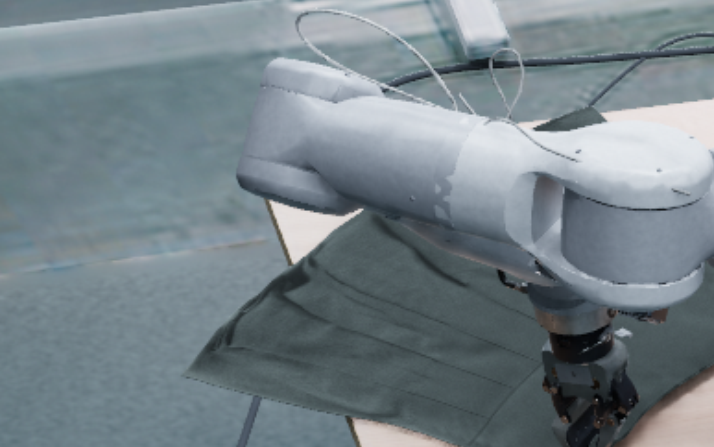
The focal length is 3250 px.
* **3D distance between the point at [532, 239] and the point at [412, 305]:** 66 cm
* **true distance the point at [635, 183] to the point at [301, 253]:** 86 cm
* **the point at [301, 253] camera depth:** 324 cm
* **more distant: the point at [312, 255] or the point at [635, 183]:** the point at [312, 255]
